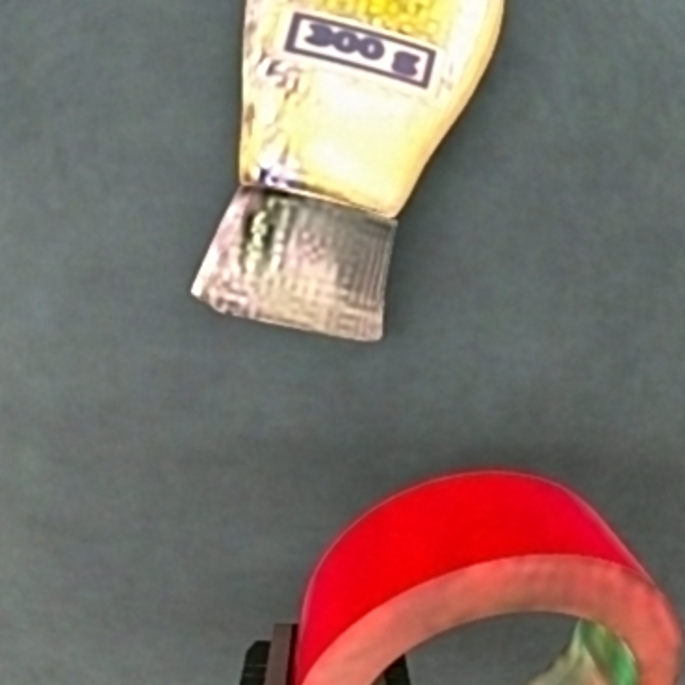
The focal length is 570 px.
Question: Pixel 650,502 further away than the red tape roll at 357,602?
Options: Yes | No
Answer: Yes

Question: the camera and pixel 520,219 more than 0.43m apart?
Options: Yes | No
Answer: No

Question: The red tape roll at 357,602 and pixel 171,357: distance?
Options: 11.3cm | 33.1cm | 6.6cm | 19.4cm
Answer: 11.3cm

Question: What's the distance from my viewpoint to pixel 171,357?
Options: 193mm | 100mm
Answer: 193mm

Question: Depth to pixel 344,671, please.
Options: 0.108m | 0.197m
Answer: 0.108m

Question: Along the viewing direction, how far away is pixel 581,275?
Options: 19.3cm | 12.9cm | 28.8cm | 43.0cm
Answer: 19.3cm

